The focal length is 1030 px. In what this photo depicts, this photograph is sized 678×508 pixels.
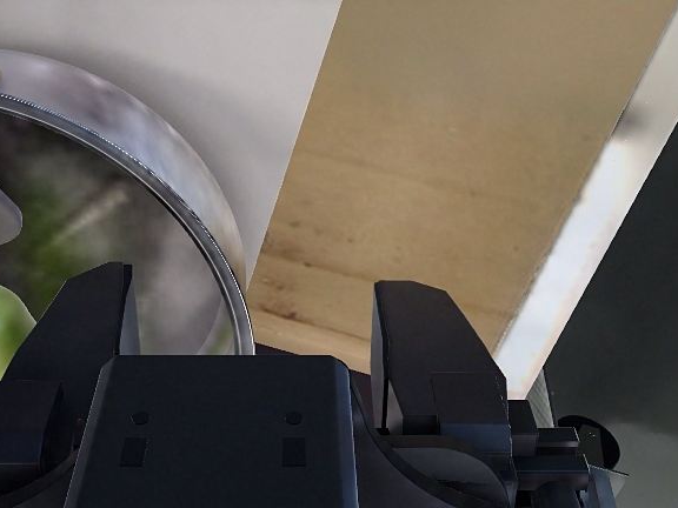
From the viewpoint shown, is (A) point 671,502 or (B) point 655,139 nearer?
(B) point 655,139

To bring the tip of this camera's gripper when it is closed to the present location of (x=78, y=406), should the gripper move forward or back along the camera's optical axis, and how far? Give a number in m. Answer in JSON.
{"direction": "back", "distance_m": 0.040}

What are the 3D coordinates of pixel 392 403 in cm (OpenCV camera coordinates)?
(0.8, 2.2, 15.2)

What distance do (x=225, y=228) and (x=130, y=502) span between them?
0.290 ft

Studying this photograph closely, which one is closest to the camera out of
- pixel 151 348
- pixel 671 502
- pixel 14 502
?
pixel 14 502

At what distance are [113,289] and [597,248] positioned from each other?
176 mm

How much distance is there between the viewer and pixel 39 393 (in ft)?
0.491

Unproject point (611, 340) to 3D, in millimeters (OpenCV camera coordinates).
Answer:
(227, 72, 873)

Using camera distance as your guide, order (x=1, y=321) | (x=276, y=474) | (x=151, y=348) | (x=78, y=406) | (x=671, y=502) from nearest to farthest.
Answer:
1. (x=276, y=474)
2. (x=78, y=406)
3. (x=1, y=321)
4. (x=151, y=348)
5. (x=671, y=502)

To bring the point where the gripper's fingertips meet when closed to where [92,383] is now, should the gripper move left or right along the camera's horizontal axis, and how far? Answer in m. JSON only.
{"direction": "left", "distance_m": 0.022}

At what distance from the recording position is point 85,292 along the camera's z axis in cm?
17.5

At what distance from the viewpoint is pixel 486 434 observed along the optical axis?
0.143m

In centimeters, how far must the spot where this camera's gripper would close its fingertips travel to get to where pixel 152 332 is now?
2.8

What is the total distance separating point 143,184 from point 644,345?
776mm

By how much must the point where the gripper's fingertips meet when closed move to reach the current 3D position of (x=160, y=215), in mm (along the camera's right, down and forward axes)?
(-18, -19, 2)

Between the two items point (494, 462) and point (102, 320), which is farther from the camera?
point (102, 320)

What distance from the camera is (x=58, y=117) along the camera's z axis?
0.495 feet

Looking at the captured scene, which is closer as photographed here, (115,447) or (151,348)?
(115,447)

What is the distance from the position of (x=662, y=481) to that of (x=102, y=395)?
92.3 centimetres

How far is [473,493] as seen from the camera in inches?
5.49

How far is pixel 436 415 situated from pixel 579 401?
79.6 centimetres

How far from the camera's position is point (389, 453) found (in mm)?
126

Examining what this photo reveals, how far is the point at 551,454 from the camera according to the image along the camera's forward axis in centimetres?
15.7

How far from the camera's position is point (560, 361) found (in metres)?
0.887

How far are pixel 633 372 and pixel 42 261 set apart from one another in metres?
0.762

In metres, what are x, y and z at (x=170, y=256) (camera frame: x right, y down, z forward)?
(-0.033, 0.001, 0.198)

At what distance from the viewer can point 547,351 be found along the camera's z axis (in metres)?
0.329
